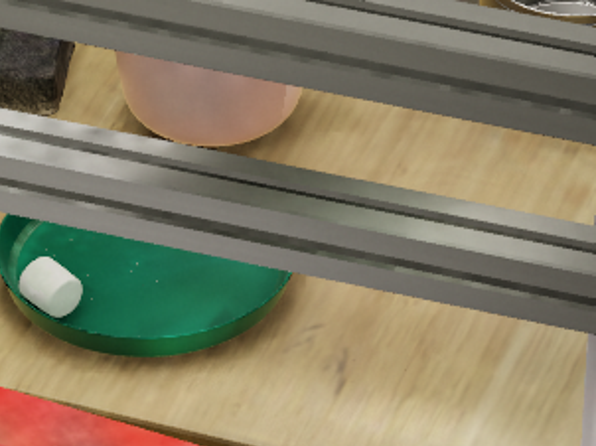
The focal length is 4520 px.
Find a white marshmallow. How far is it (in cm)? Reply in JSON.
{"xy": [44, 279], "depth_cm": 272.9}
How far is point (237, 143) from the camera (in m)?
2.862
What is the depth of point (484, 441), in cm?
264.0
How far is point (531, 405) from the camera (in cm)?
266.3
